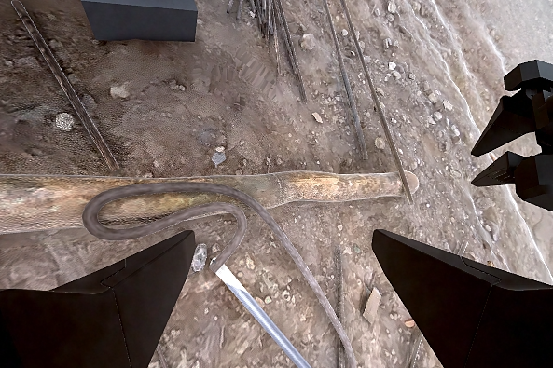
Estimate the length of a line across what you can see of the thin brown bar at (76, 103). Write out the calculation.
True size ~ 26.4 cm
Edges: (14, 0), (116, 170)
Size in the image = sqrt((116 - 14)**2 + (170 - 0)**2) = 198 px
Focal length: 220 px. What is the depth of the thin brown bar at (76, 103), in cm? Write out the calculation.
Depth = focal length * true size / size in the image = 220 * 26.4 / 198 = 29.3 cm
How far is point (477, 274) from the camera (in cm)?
6.2
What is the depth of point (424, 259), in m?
0.08
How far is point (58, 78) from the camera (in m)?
0.29
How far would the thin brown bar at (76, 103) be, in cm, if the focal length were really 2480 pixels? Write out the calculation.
Depth = focal length * true size / size in the image = 2480 * 26.4 / 198 = 330.7 cm
